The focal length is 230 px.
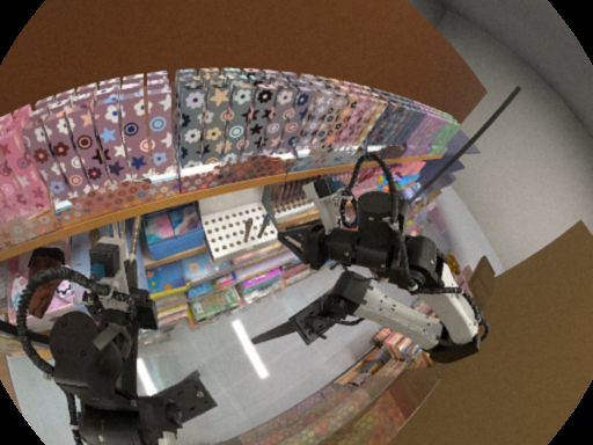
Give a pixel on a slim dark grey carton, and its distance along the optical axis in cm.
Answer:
[232, 139], 33.4 cm

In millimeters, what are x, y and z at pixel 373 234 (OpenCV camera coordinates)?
(107, 17, 308)

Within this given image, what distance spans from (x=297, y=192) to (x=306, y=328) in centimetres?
33.9

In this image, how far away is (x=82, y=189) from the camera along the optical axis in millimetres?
232

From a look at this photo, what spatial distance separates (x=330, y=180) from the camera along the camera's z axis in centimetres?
37.3

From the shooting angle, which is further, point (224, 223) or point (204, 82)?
point (224, 223)

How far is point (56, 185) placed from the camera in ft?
0.636

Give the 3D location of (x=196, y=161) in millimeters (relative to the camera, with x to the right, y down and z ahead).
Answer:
(-158, -96, 332)

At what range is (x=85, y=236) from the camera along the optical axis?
0.346m

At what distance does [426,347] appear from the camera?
0.387 metres

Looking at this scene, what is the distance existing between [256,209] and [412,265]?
1.410ft

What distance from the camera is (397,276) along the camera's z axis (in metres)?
0.310

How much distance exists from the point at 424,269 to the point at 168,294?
700 millimetres

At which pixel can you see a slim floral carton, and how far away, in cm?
[323, 103], 36.4 cm

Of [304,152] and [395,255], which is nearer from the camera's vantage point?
[395,255]

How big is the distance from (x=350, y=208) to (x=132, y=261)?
0.857m

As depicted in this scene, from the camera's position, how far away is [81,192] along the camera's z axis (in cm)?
23.5

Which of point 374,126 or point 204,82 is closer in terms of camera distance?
point 204,82

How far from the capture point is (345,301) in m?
0.439
